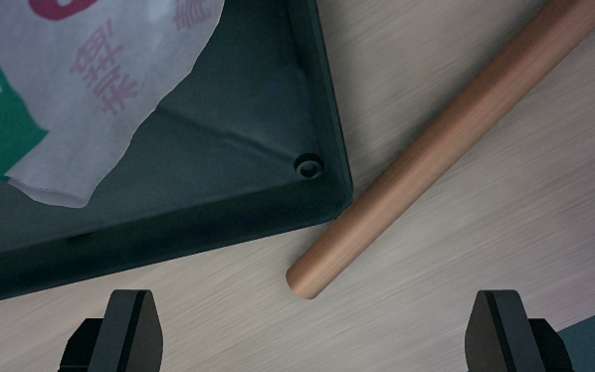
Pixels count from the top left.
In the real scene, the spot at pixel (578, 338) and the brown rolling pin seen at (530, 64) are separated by 180.3 centimetres, point to point.
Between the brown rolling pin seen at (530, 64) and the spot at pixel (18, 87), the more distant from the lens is the brown rolling pin seen at (530, 64).
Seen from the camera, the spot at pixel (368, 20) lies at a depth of 27.2 centimetres.
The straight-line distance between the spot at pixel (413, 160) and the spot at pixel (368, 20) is 7.4 centimetres.
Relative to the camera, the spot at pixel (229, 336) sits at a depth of 41.2 centimetres.
